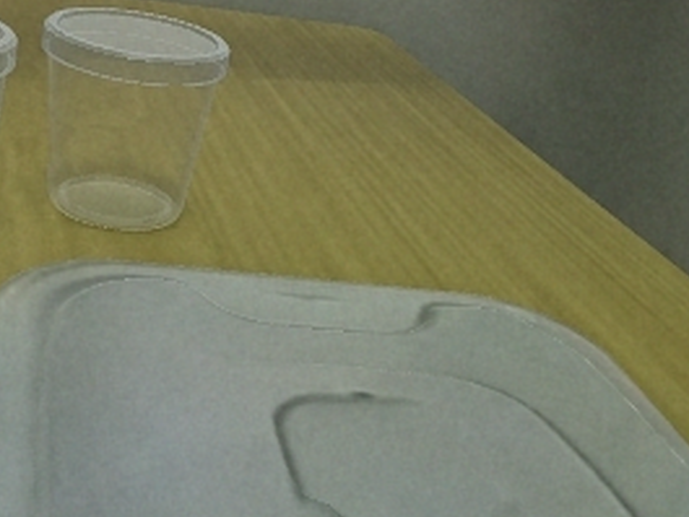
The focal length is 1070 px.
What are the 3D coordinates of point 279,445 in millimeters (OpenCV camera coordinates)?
(-13, 39, 222)

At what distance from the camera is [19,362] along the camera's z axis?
23.0cm

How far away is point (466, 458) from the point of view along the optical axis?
23.3 cm

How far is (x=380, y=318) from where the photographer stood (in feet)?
0.954

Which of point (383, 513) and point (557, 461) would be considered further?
point (557, 461)

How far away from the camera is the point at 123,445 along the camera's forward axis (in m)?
0.208

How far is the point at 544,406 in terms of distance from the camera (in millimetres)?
263

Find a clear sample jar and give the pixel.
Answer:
[162,92]

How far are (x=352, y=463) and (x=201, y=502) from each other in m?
0.038

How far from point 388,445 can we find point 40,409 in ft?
0.244

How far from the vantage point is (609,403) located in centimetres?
27.2

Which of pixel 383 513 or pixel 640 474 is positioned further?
pixel 640 474

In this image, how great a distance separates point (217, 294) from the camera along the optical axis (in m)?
0.282

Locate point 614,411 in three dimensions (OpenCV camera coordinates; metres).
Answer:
(0.065, 0.037, 0.269)

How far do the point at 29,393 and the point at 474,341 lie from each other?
120 millimetres

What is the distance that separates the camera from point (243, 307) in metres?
0.278

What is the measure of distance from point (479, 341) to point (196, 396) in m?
0.088
